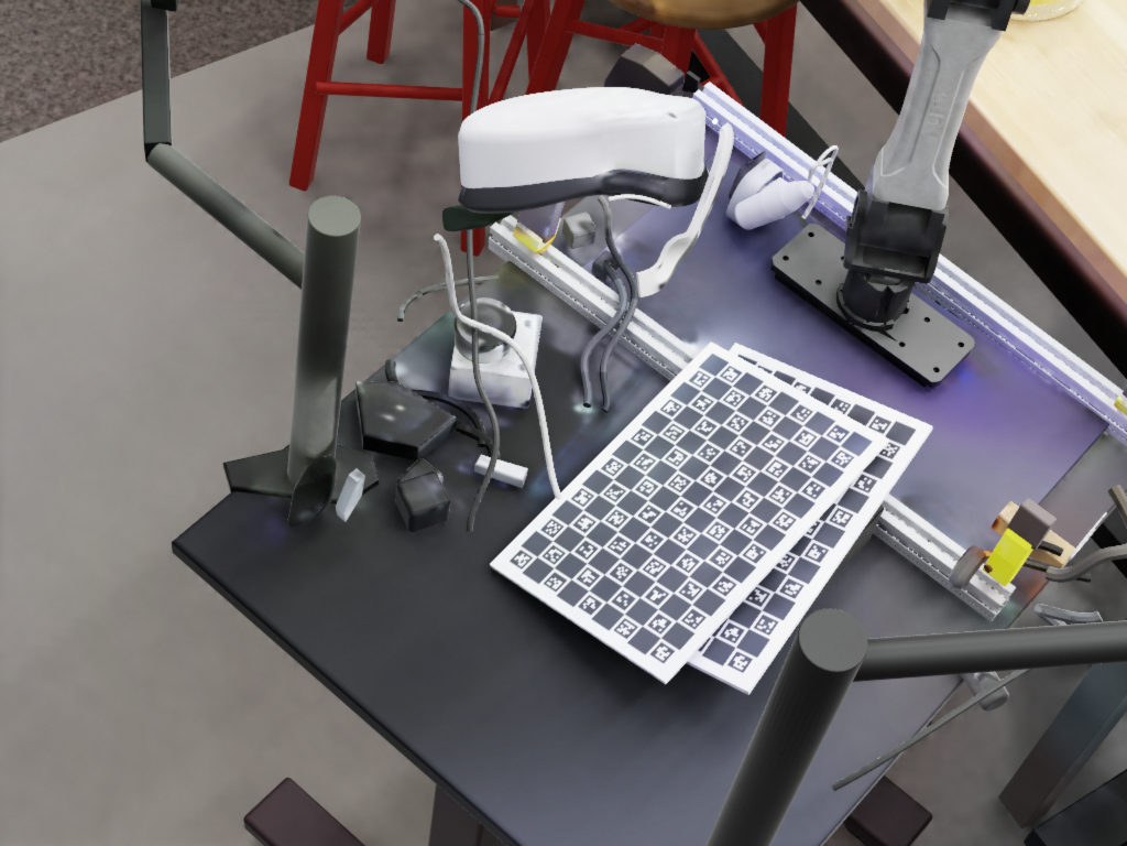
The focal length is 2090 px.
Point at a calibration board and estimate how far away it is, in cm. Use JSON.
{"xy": [796, 454], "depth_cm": 181.8}
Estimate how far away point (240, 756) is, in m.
2.570
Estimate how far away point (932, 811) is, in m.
2.620
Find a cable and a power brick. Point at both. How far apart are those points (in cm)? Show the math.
Cable: pixel (586, 365), depth ≈ 191.9 cm
Power brick: pixel (419, 429), depth ≈ 184.8 cm
Offset across the image ≈ 15.9 cm
Depth offset = 191.9 - 184.8 = 7.1 cm
Total distance = √(offset across the image² + depth offset²) = √(15.9² + 7.1²) = 17.4 cm
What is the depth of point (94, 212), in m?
2.986
